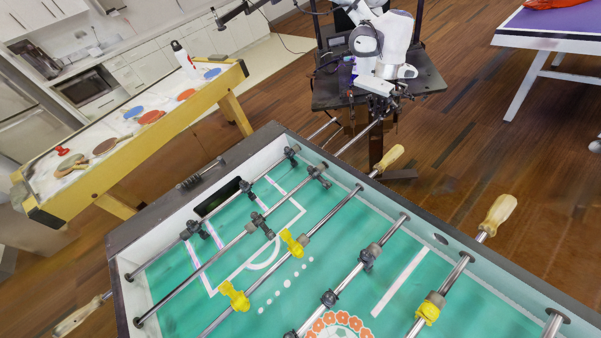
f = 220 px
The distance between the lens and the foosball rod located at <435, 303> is 441 millimeters.
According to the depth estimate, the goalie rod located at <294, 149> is 842 millimeters from the camera.
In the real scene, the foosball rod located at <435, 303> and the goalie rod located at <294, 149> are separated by 600 millimeters, point to point.
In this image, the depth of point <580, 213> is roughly 1211 millimeters.
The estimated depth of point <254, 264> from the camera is 678 millimeters.
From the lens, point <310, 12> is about 732 millimeters away.
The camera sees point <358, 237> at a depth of 656 millimeters.
